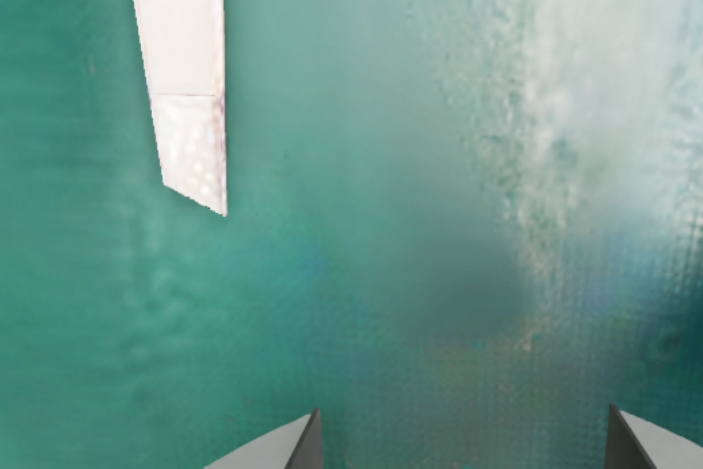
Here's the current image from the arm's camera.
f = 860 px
Euclidean distance, fingertips → point x=3, y=443? Give it in centimeters. Round it.
=> about 11 centimeters
